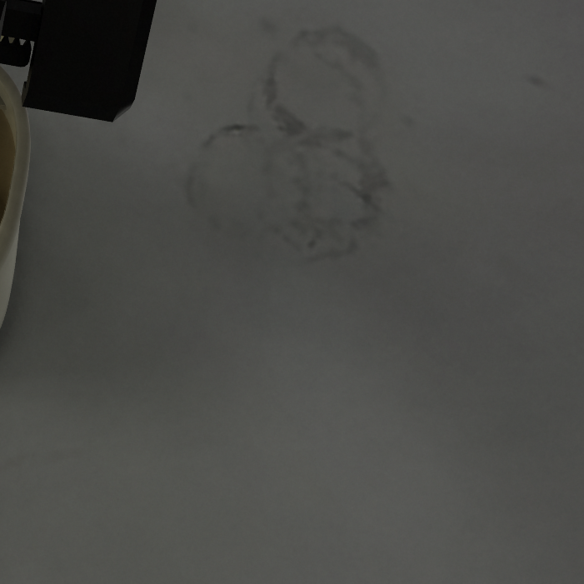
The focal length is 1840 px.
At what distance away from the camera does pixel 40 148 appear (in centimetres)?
94.6

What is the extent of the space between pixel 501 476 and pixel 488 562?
45 mm

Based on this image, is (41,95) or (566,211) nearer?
(41,95)

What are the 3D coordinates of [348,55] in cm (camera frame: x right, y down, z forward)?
(3.0, -12.7, 99.4)

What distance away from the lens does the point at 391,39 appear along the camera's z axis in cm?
100.2

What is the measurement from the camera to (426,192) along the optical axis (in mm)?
974

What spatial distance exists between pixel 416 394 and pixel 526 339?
0.07m

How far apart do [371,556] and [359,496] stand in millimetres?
31

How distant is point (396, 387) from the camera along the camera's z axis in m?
0.93

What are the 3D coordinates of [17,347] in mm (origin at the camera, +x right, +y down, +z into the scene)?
(-136, 28, 908)

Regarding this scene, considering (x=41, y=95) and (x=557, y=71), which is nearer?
(x=41, y=95)

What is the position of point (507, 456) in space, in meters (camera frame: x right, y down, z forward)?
(0.109, 0.083, 0.932)

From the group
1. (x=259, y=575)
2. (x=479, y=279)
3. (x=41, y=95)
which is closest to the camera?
(x=41, y=95)

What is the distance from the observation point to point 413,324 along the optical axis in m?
0.95

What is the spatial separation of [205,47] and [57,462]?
0.24 m

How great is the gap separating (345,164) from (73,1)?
0.35 m

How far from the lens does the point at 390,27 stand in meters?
1.00

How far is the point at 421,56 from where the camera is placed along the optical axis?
1.00 m

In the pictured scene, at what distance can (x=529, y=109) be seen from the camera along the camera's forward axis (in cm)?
100.1

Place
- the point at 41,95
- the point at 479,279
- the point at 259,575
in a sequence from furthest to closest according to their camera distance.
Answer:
the point at 479,279 > the point at 259,575 > the point at 41,95

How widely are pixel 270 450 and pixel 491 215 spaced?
0.583ft

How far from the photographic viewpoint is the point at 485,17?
1016mm
